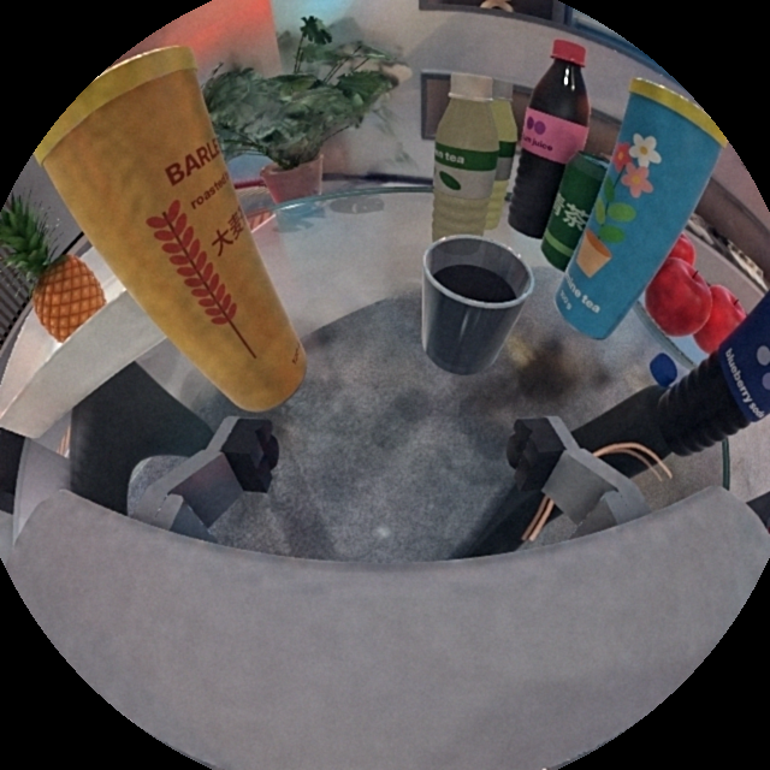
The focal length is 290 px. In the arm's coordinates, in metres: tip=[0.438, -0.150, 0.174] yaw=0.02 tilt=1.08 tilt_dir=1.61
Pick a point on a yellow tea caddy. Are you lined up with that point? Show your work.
Yellow tea caddy: pixel (157, 171)
Going straight down, the gripper lands at: (397, 478)
Offset right in the picture ≈ -0.069 m
Offset up in the picture ≈ 0.053 m
Picture right, in the arm's axes = (cos(yaw), sin(yaw)) = (cos(0.02), sin(0.02)) = (1.000, 0.020)
Picture up, in the arm's axes = (-sin(yaw), cos(yaw)) = (-0.020, 1.000)
Move = offset right × picture right + offset up × picture up = -0.069 × (1.000, 0.020) + 0.053 × (-0.020, 1.000) = (-0.070, 0.052) m
New position = tip + move = (0.438, -0.150) + (-0.070, 0.052) = (0.368, -0.098) m
Length of the move = √((-0.070)² + 0.052²) = 0.087 m
Lined up (within 0.02 m)? 0.087 ≥ 0.02, so no
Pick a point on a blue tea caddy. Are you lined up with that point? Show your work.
Blue tea caddy: pixel (632, 237)
Going straight down, the gripper lands at: (397, 478)
Offset right in the picture ≈ 0.153 m
Offset up in the picture ≈ 0.107 m
Picture right, in the arm's axes = (cos(yaw), sin(yaw)) = (cos(0.02), sin(0.02)) = (1.000, 0.020)
Picture up, in the arm's axes = (-sin(yaw), cos(yaw)) = (-0.020, 1.000)
Move = offset right × picture right + offset up × picture up = 0.153 × (1.000, 0.020) + 0.107 × (-0.020, 1.000) = (0.151, 0.110) m
New position = tip + move = (0.438, -0.150) + (0.151, 0.110) = (0.589, -0.040) m
Length of the move = √(0.151² + 0.110²) = 0.187 m
Lined up (within 0.02 m)? 0.187 ≥ 0.02, so no
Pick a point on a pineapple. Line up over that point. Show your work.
Pineapple: pixel (73, 279)
Going straight down, the gripper lands at: (397, 478)
Offset right in the picture ≈ -0.348 m
Offset up in the picture ≈ 0.158 m
Picture right, in the arm's axes = (cos(yaw), sin(yaw)) = (cos(0.02), sin(0.02)) = (1.000, 0.020)
Picture up, in the arm's axes = (-sin(yaw), cos(yaw)) = (-0.020, 1.000)
Move = offset right × picture right + offset up × picture up = -0.348 × (1.000, 0.020) + 0.158 × (-0.020, 1.000) = (-0.351, 0.151) m
New position = tip + move = (0.438, -0.150) + (-0.351, 0.151) = (0.087, 0.001) m
Length of the move = √((-0.351)² + 0.151²) = 0.382 m
Lined up to begin with (within 0.02 m)? 0.382 ≥ 0.02, so no
